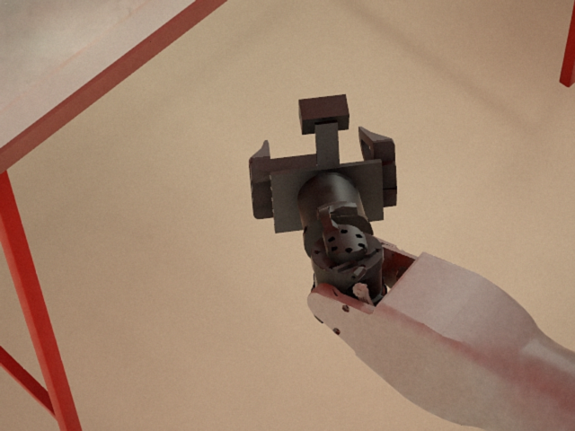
The real-world distance between pixel [2, 153] and pixel [311, 304] is approximately 0.50 m.
The distance from the camera to pixel [525, 405] is 1.26 m.
Pixel [525, 405] lies at a distance from pixel [405, 321] of about 0.12 m.
Pixel [311, 304] lies at roughly 1.32 m from the camera.
Between pixel [268, 170] and pixel [327, 251], the distance is 0.14 m.
From where the picture was taken, pixel [268, 170] is about 1.43 m away.
The estimated depth of pixel [327, 251] from the camera is 1.32 m.
Along the camera's viewing axis, pixel [405, 321] is 1.27 m out.
